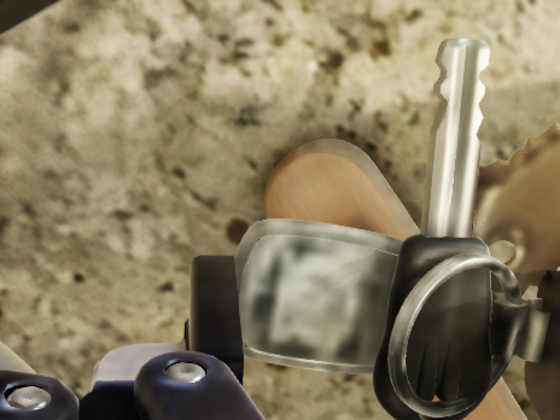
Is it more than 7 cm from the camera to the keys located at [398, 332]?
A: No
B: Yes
B: Yes

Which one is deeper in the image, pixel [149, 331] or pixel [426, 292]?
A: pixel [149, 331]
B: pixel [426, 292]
A: pixel [149, 331]

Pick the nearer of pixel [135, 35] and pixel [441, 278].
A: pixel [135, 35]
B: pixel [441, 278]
B: pixel [441, 278]

